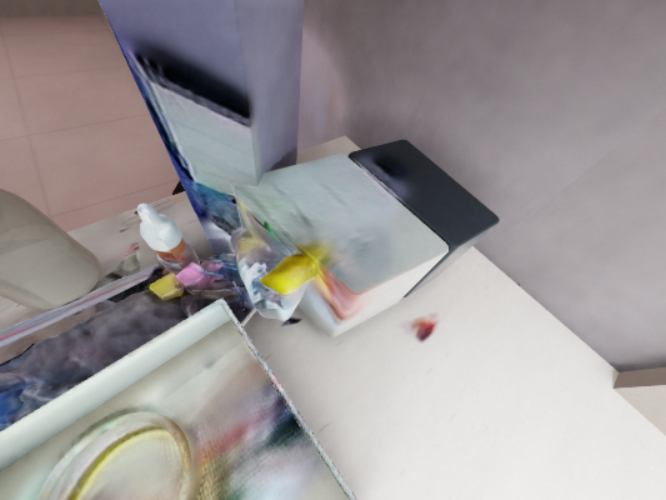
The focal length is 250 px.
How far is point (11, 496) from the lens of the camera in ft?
0.258

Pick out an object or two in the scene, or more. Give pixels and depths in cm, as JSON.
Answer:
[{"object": "black panel", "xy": [387, 161], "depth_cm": 14.9}, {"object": "open box", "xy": [263, 426], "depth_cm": 9.8}, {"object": "ring", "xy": [185, 485], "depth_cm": 8.4}, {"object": "white box", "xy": [325, 238], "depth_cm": 11.2}, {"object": "translucent squeeze bottle", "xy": [10, 256], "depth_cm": 10.6}]

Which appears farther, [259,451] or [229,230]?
[229,230]

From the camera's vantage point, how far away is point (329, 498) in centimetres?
9.0

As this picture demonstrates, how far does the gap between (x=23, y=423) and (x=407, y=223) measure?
0.153 meters

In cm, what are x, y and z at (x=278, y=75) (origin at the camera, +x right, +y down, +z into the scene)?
(-2.5, -8.1, 11.5)

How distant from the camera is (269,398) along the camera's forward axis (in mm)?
103

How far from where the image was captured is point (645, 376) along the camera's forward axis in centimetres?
15.6

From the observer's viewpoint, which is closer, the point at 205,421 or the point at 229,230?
the point at 205,421

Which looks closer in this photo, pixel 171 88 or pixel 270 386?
pixel 171 88

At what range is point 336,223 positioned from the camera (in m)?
0.117

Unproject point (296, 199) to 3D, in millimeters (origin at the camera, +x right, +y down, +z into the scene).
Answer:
(-17, -25, 122)

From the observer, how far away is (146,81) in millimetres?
83

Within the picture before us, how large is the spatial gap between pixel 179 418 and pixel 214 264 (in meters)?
0.077

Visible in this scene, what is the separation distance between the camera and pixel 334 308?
0.119 meters

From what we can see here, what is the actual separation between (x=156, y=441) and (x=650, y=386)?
0.859 feet

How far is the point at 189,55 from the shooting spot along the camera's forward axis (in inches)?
3.04

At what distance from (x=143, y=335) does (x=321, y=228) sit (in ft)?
0.336
